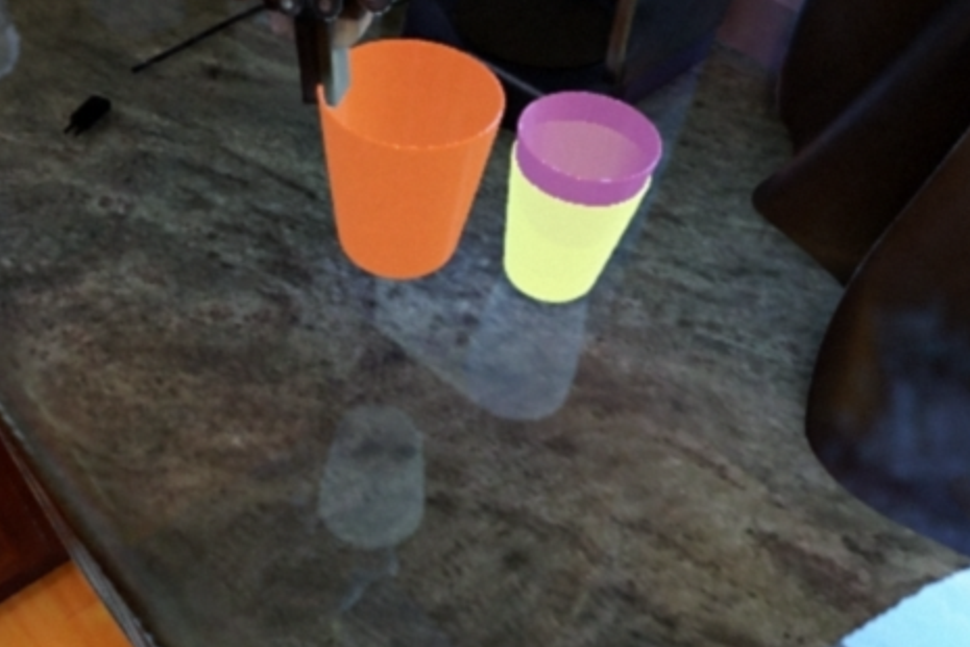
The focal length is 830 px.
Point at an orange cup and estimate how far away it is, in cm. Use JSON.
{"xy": [407, 163], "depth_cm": 32.5}
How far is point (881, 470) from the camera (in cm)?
44.6
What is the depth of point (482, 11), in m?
0.65
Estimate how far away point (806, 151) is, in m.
0.59
